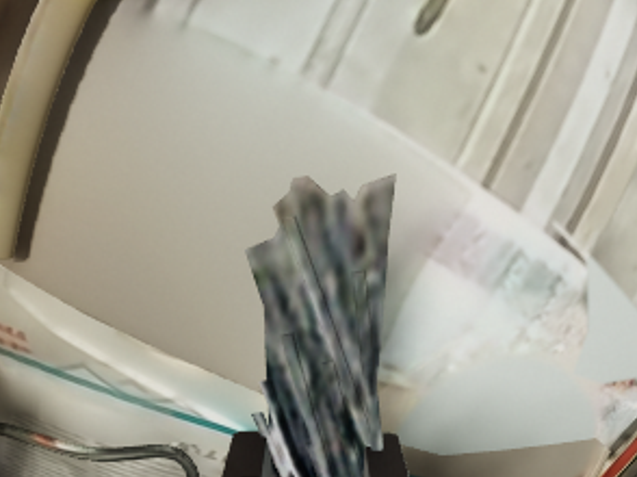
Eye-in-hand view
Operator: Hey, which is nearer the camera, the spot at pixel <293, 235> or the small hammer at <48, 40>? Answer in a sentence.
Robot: In the comparison between the spot at pixel <293, 235> and the small hammer at <48, 40>, the closer to the camera is the spot at pixel <293, 235>.
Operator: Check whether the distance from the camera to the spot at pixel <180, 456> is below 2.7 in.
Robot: Nope.
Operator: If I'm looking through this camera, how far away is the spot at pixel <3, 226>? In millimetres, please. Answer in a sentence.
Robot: Relative to the camera, the spot at pixel <3, 226> sits at a depth of 135 mm.
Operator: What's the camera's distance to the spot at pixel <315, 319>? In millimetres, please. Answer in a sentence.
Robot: The estimated depth of the spot at pixel <315, 319> from the camera is 85 mm.
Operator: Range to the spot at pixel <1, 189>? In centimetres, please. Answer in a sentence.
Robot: In camera coordinates, the spot at pixel <1, 189> has a depth of 13.0 cm.
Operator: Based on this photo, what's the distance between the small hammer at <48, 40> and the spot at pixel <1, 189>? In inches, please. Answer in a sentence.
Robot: Measured in 3D, the distance from the small hammer at <48, 40> to the spot at pixel <1, 189> is 2.1 in.
